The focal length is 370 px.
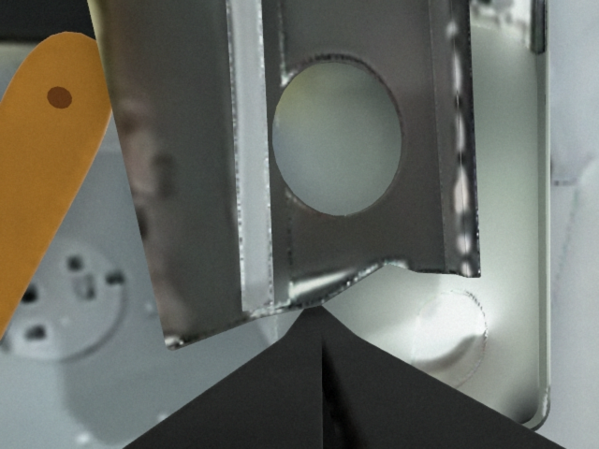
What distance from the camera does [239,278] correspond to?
8.5 centimetres

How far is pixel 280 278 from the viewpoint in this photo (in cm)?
8.9

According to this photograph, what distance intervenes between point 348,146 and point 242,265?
5.0cm

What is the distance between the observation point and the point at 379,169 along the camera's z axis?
0.111 m

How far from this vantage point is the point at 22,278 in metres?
0.079

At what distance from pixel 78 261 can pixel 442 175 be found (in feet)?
0.316

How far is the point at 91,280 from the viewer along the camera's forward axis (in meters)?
0.090

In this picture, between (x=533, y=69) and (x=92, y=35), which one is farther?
(x=533, y=69)

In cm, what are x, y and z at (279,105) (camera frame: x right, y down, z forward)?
(-0.5, -3.2, 10.0)

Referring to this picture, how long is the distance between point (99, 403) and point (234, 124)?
77 mm

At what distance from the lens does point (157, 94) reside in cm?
7.5

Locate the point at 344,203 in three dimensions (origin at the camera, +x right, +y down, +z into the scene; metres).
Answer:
(0.013, -0.006, 0.109)

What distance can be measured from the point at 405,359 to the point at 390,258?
0.041 meters

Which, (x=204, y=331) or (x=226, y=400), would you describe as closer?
(x=226, y=400)

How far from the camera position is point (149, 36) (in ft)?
0.241

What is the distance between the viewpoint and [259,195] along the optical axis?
0.078m

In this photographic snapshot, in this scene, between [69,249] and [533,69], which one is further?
[533,69]

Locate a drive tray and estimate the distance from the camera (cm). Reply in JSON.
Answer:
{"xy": [216, 59], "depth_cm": 7.9}
